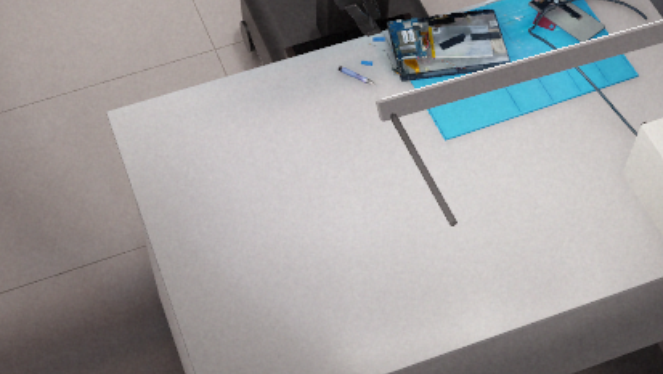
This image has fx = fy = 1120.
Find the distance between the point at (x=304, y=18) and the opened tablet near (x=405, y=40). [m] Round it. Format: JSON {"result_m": 0.8}
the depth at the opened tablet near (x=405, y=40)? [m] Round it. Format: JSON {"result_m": 2.4}
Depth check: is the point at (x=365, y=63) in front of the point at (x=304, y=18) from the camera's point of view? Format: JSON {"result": true}
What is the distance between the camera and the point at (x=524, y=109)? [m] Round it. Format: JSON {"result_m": 2.3}
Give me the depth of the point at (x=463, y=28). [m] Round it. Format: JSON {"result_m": 2.4}
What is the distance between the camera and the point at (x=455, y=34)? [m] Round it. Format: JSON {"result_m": 2.4}
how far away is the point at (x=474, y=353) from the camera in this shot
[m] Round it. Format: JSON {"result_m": 2.1}
